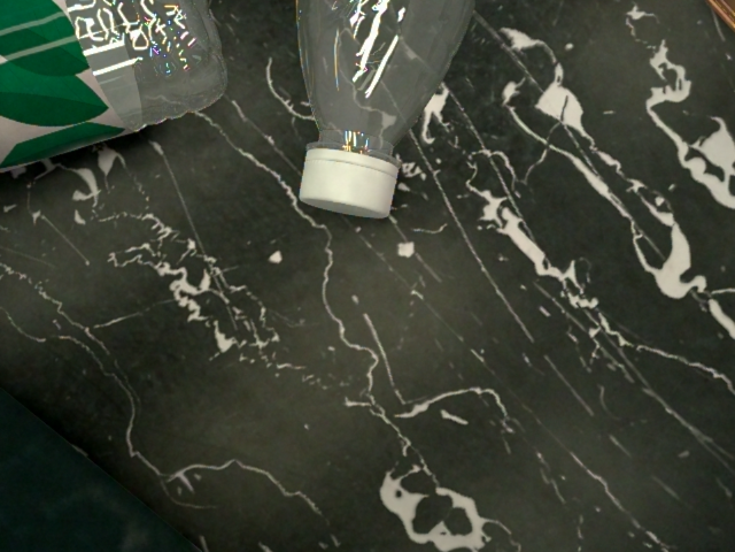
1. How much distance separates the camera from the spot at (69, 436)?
28.7 cm.
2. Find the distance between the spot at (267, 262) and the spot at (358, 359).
5.0 cm.
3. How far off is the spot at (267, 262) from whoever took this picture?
29.0 cm.
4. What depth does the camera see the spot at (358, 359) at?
28.8 cm.
